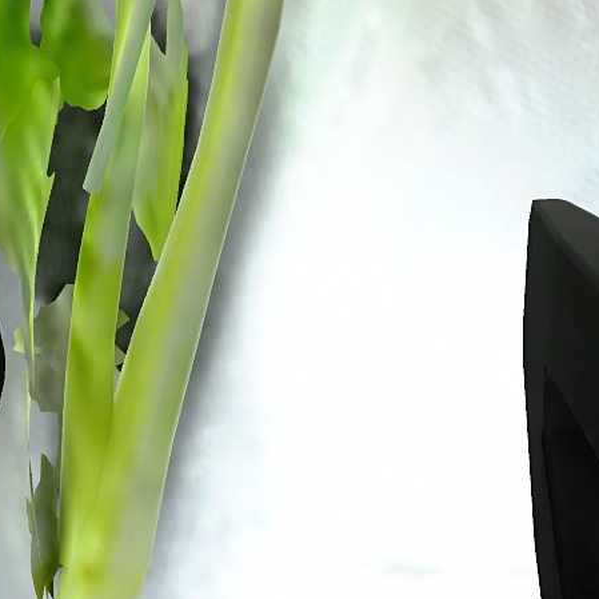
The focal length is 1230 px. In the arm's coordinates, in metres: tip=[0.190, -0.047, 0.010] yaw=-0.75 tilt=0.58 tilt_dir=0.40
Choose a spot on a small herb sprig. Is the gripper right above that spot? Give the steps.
Small herb sprig: at (106, 446)
Spot straight below the gripper: (206, 261)
Gap right in the picture ≈ -0.011 m
Gap up in the picture ≈ -0.022 m
Picture right, in the arm's axes = (cos(yaw), sin(yaw)) = (cos(-0.75), sin(-0.75)) = (0.732, -0.682)
Picture up, in the arm's axes = (-sin(yaw), cos(yaw)) = (0.682, 0.732)
Move = gap right × picture right + gap up × picture up = -0.011 × (0.732, -0.682) + (-0.022) × (0.682, 0.732) = (-0.023, -0.009) m
Target = tip + move = (0.190, -0.047) + (-0.023, -0.009) = (0.167, -0.056) m
Length of the move = √((-0.023)² + (-0.009)²) = 0.025 m
Lined up (within 0.02 m)? 0.025 ≥ 0.02, so no
